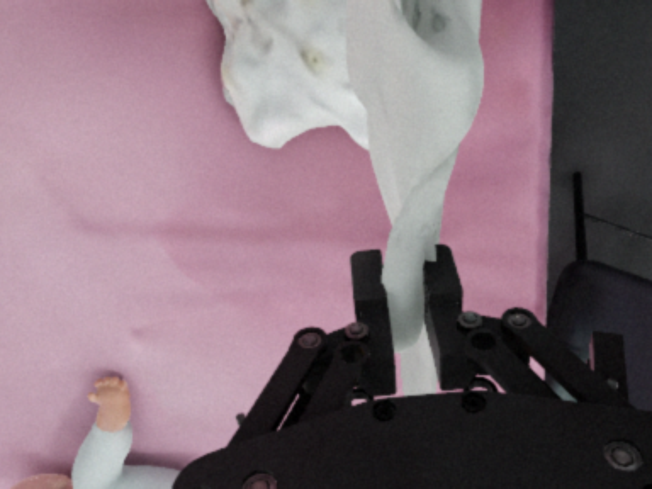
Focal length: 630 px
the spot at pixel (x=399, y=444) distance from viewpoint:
0.11 meters
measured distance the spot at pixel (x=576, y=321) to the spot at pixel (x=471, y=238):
0.61 meters
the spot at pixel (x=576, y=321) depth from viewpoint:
1.03 meters
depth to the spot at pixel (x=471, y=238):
0.51 meters
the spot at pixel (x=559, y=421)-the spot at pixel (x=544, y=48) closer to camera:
The spot at pixel (x=559, y=421)
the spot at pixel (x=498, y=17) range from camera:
0.40 meters
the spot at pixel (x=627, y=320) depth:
1.00 meters
